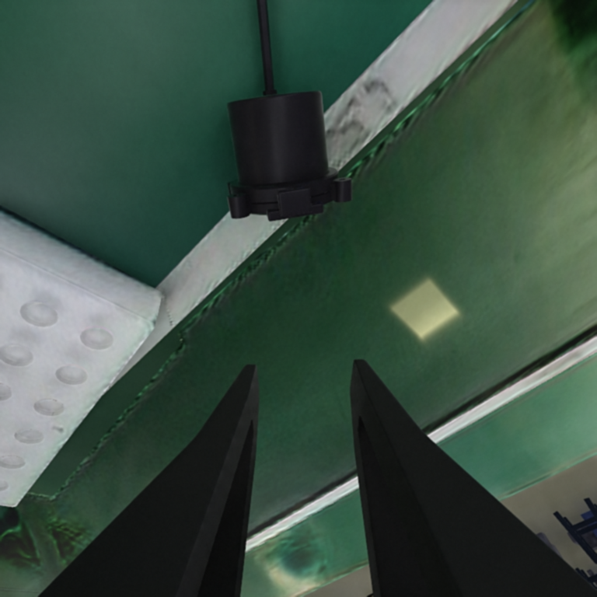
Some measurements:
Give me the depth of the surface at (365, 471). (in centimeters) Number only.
8.6
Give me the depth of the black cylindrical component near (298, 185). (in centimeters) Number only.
19.5
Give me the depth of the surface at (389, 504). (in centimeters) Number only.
8.3
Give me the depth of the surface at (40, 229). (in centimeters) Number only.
24.8
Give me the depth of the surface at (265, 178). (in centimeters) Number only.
19.9
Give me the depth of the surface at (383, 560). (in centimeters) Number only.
7.7
